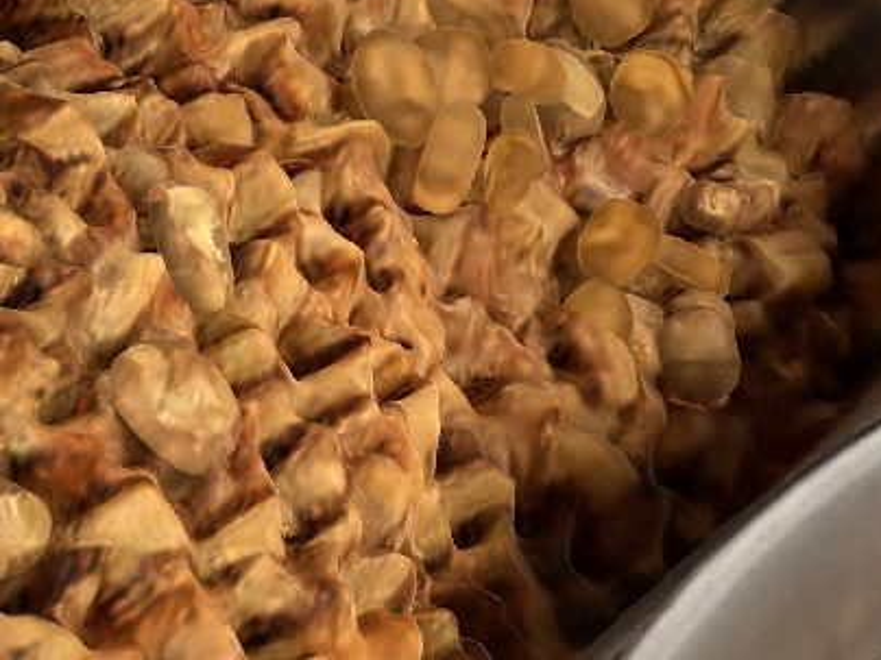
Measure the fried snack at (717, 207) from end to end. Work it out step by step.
True span ≈ 2.0 cm
Edges: (689, 198), (750, 218)
Span in the image = √((750 - 689)² + (218 - 198)²) = 64 px
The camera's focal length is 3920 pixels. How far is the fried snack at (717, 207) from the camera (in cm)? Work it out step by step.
Distance from the camera = focal length · true span / span in the image = 3920 · 2.0 / 64 = 122.5 cm
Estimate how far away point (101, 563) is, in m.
0.955
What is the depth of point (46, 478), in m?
0.962
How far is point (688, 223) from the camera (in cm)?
120.6
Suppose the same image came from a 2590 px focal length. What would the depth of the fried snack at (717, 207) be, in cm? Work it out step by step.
Distance from the camera = focal length · true span / span in the image = 2590 · 2.0 / 64 = 80.9 cm
